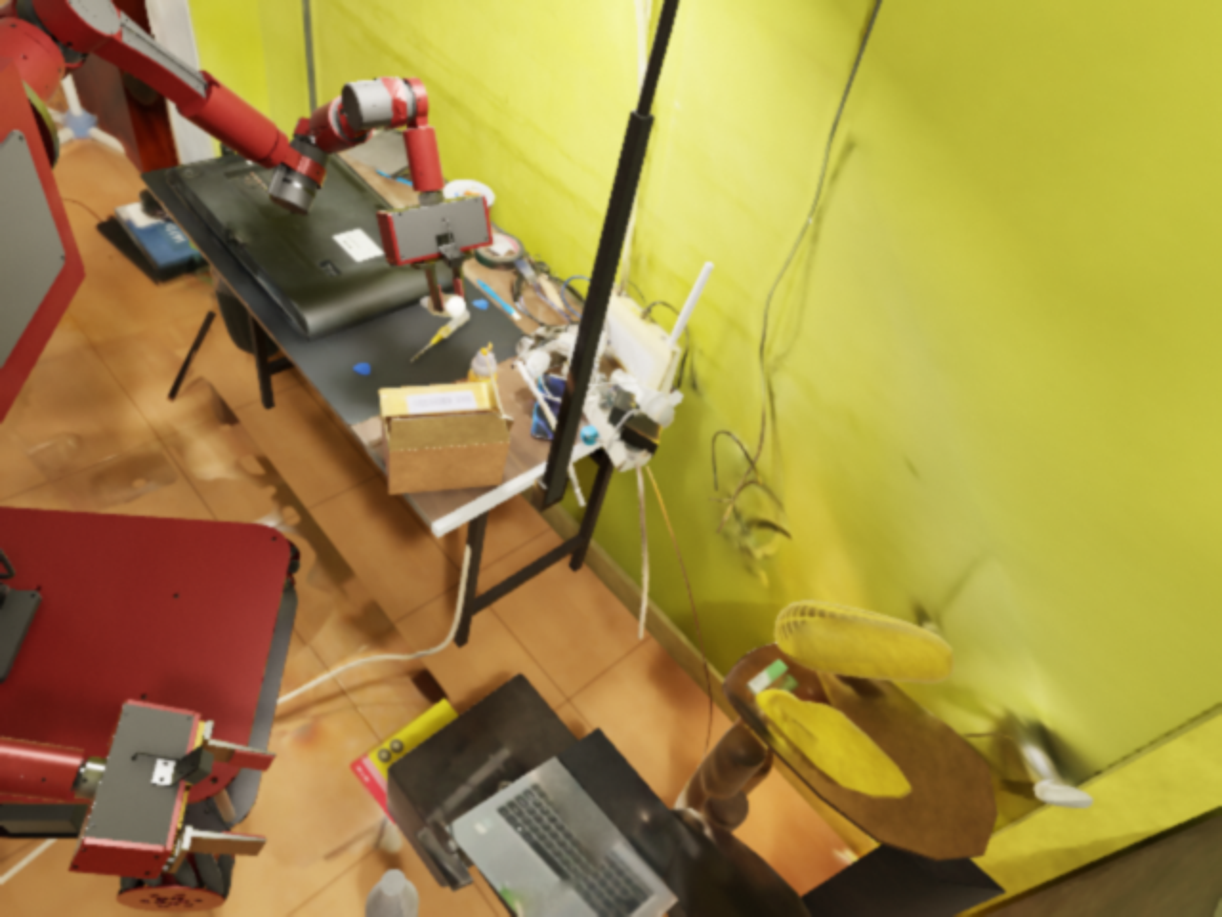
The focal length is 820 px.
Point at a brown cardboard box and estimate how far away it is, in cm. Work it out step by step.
Position in the image: (447, 457)
Opposite edges: (382, 433), (513, 418)
Apparent size = √((513 - 382)² + (433 - 418)²) = 132 px
True size ≈ 20.2 cm
Distance = focal length · true size / apparent size = 820 · 20.2 / 132 = 125.5 cm
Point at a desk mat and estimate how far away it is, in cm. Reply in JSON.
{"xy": [388, 367], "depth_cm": 146.1}
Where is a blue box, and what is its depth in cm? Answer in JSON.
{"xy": [151, 237], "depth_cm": 248.8}
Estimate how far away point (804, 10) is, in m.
1.10
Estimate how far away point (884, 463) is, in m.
1.32
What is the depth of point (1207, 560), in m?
1.01
